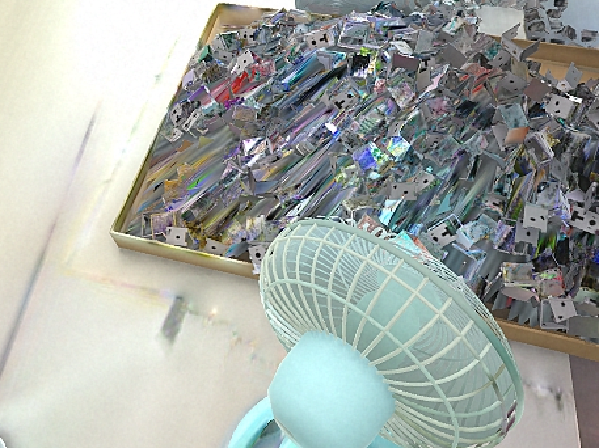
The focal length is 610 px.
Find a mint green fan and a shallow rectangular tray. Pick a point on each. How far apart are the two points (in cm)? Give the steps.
Mint green fan: at (378, 375), depth ≈ 42.1 cm
Shallow rectangular tray: at (172, 250), depth ≈ 75.1 cm
Difference in the image plane ≈ 17.7 cm
Depth difference = 75.1 - 42.1 = 33.0 cm
Total distance = √(difference in the image plane² + depth difference²) = √(17.7² + 33.0²) = 37.4 cm
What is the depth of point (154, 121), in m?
0.915
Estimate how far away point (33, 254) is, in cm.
81.0
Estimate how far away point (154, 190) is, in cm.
83.3
